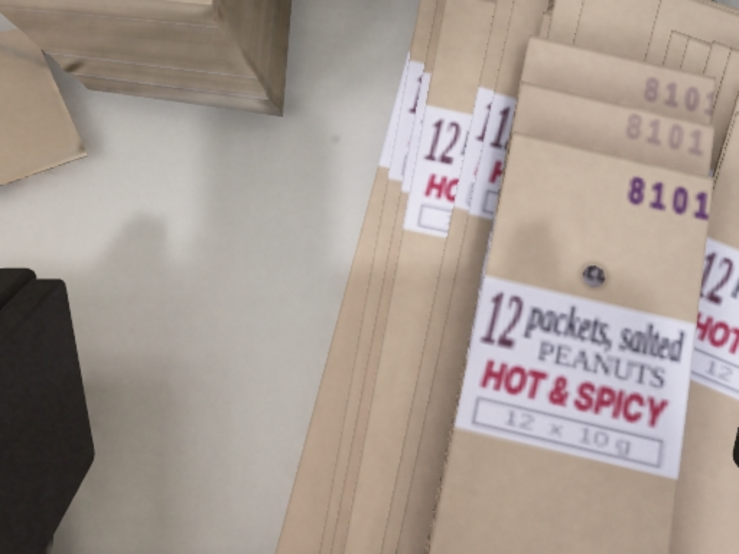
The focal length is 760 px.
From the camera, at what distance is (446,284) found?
0.168 metres

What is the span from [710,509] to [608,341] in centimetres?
3.9

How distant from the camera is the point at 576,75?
174mm

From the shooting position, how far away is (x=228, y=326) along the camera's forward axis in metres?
0.167

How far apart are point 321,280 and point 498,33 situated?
0.075 m

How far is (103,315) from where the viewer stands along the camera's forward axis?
0.165m

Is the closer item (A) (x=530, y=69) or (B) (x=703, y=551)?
(B) (x=703, y=551)

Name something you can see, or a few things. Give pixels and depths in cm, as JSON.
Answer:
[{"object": "stiff card strip", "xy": [583, 436], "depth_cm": 14.7}]

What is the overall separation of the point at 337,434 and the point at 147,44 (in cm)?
8.9

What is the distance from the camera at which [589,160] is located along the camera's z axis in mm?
163

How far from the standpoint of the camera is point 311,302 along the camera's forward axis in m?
0.170

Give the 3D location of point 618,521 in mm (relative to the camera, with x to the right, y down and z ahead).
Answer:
(47, 46, 143)

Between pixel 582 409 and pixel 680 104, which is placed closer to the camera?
pixel 582 409

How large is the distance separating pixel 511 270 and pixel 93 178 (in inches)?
3.77

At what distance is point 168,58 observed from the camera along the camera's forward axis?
0.519ft

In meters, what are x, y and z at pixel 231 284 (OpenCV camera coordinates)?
(-0.031, 0.002, 0.169)

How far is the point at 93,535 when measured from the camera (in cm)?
15.4
